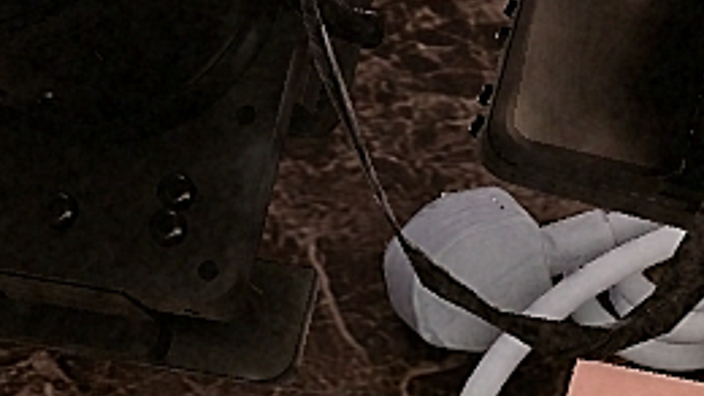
Pixel (x=402, y=14) is at a depth of 99.9cm.
A straight line from pixel (x=402, y=14) to pixel (x=445, y=93) would be 2.7cm long.
The depth of pixel (x=445, y=93) is 98.2cm.
The depth of pixel (x=166, y=139) is 66.8cm.
From pixel (x=236, y=302) to pixel (x=540, y=104) it is 5.8cm.
The distance of pixel (x=504, y=269) from pixel (x=104, y=310) is about 24.2cm.
Seen from the camera, pixel (x=504, y=269) lies at a depth of 91.2cm.
The distance between the lens and pixel (x=236, y=302) is 66.3cm.
